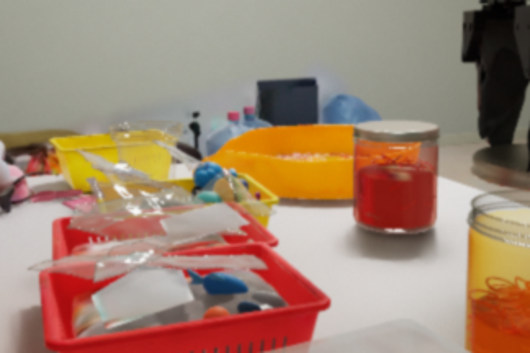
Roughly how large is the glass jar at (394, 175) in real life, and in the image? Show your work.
Actual size ≈ 8.8 cm
Endpoints: (394, 233), (395, 143)
Size in pixels = sqrt((395 - 394)^2 + (233 - 143)^2) = 90 px
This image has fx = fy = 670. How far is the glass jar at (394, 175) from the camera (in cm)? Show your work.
Depth = focal length * actual size / size in pixels = 670 * 8.8 / 90 = 65.5 cm
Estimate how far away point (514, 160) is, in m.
0.358
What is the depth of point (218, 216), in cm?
49.4
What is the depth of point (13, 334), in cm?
46.4
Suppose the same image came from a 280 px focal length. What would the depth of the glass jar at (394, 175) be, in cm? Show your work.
Depth = focal length * actual size / size in pixels = 280 * 8.8 / 90 = 27.4 cm
